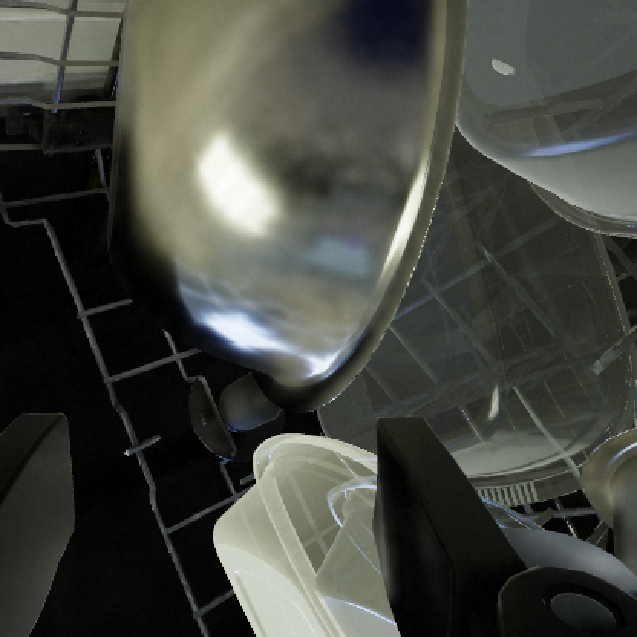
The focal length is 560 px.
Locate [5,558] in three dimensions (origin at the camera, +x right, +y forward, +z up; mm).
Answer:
(-37, 62, -28)

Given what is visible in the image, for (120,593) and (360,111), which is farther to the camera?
(120,593)

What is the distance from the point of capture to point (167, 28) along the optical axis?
7.14 inches

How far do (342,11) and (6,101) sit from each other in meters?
0.289

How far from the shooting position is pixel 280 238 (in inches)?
7.57

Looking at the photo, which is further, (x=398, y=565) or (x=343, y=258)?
(x=343, y=258)

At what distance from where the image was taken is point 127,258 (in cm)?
22.5

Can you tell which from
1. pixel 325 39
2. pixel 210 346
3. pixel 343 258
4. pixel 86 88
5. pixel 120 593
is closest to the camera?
pixel 325 39

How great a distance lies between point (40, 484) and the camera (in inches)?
2.92

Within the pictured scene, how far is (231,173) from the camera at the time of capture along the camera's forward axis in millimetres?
183

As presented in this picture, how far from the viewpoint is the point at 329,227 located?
0.627 feet

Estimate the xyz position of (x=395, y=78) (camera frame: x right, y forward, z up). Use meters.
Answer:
(0.024, 0.179, 0.077)

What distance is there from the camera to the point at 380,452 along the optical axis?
0.289 ft

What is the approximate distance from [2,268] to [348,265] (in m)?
0.623

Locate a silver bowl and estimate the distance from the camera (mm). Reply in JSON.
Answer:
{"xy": [349, 29], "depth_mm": 175}

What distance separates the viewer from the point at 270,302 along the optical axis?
8.30 inches

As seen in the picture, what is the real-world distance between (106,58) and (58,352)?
1.950 feet

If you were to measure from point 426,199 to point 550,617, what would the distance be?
0.502ft
